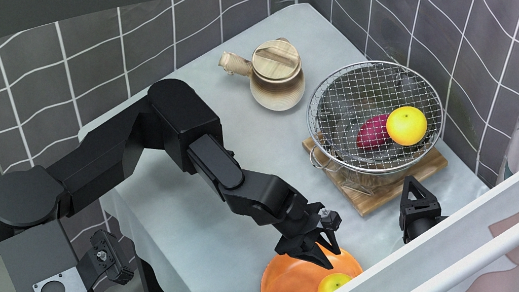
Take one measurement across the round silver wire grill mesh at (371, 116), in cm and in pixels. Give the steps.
True size ≈ 26.1 cm
Edge pixels: (306, 116), (443, 116)
Size in the image = 443 - 306 = 137 px
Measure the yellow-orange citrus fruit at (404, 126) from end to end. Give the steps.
True size ≈ 7.3 cm
Edge pixels: (392, 139), (420, 111)
Size in the image = √((420 - 392)² + (139 - 111)²) = 40 px
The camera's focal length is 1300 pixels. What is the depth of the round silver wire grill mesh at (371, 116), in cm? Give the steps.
Depth = focal length · true size / size in the image = 1300 · 26.1 / 137 = 247.7 cm
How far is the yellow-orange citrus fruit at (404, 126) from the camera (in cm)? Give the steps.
Depth = focal length · true size / size in the image = 1300 · 7.3 / 40 = 237.2 cm
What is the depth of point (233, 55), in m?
2.66
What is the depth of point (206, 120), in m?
2.32
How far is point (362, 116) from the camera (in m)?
2.57
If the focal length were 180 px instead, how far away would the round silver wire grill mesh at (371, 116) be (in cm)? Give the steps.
Depth = focal length · true size / size in the image = 180 · 26.1 / 137 = 34.3 cm
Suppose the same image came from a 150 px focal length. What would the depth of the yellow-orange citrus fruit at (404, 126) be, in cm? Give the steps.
Depth = focal length · true size / size in the image = 150 · 7.3 / 40 = 27.4 cm
